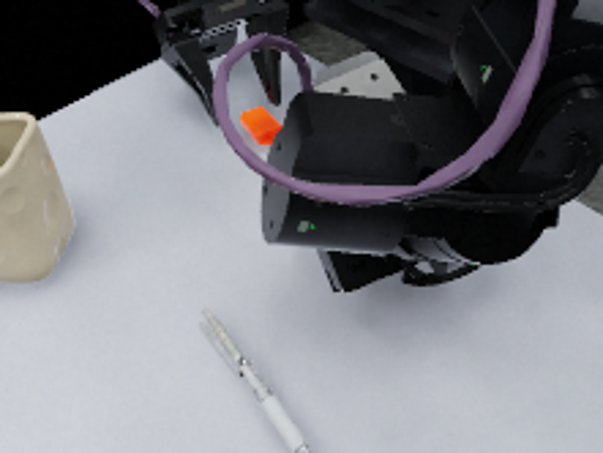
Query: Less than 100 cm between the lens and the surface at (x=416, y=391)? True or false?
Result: True
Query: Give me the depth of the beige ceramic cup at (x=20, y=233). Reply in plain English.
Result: Measured from the camera, the beige ceramic cup at (x=20, y=233) is 54.8 cm away.
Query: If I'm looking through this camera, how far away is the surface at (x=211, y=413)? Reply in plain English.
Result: Measured from the camera, the surface at (x=211, y=413) is 48.3 cm away.
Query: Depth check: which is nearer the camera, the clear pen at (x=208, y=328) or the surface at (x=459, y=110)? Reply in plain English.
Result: In the comparison between the clear pen at (x=208, y=328) and the surface at (x=459, y=110), the closer to the camera is the surface at (x=459, y=110).
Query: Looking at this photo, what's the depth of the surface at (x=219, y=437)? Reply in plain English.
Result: From where the picture was taken, the surface at (x=219, y=437) is about 46.9 cm away.
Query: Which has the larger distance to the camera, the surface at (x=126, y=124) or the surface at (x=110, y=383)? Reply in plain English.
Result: Ranking the surface at (x=126, y=124) and the surface at (x=110, y=383) by depth, the farther comes out as the surface at (x=126, y=124).
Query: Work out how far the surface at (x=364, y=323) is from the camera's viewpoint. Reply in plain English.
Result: In camera coordinates, the surface at (x=364, y=323) has a depth of 53.0 cm.
